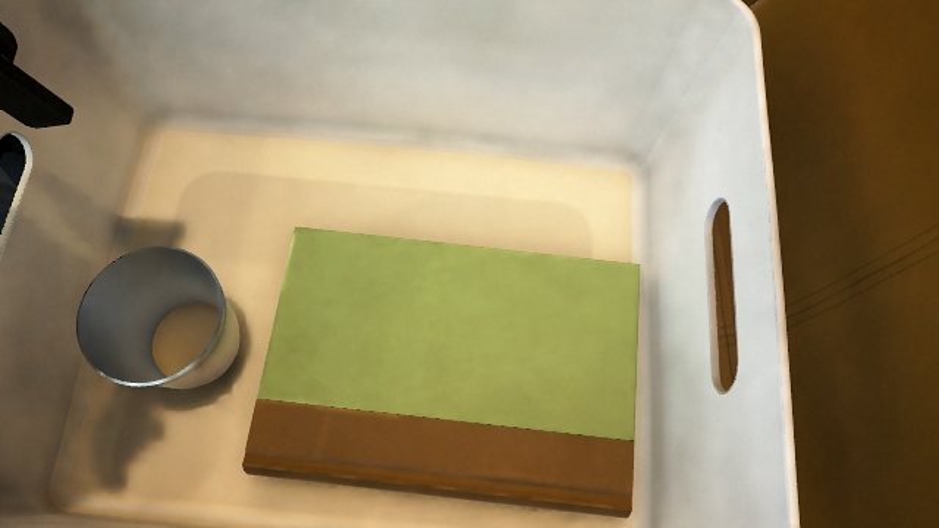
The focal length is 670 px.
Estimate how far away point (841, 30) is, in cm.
34.1
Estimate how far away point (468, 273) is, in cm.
41.4
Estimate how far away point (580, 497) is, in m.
0.372
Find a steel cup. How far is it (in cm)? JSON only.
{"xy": [153, 342], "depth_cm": 42.2}
